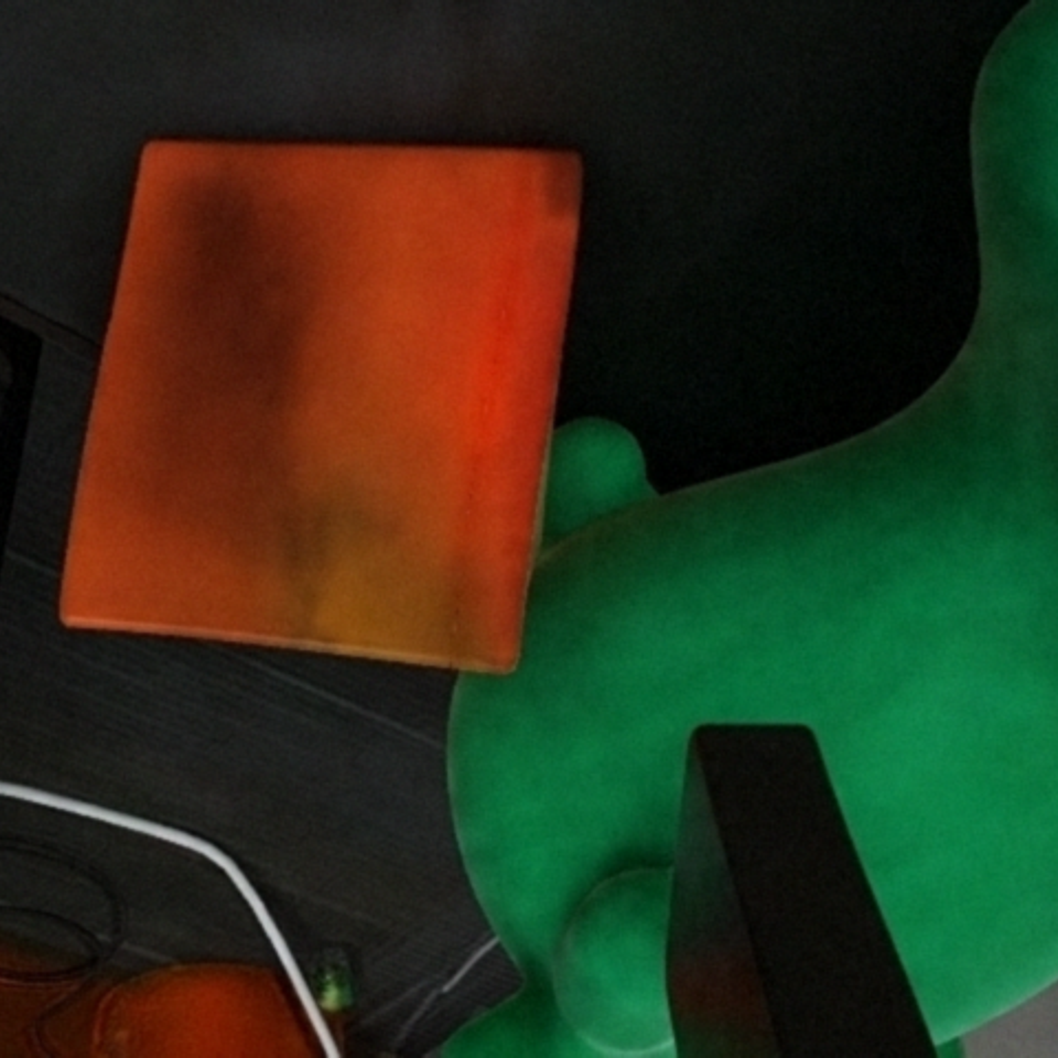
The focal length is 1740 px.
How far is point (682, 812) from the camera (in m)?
0.103
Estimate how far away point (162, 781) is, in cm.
150.7
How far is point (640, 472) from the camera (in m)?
0.182
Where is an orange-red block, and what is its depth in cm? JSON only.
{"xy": [380, 331], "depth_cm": 15.4}
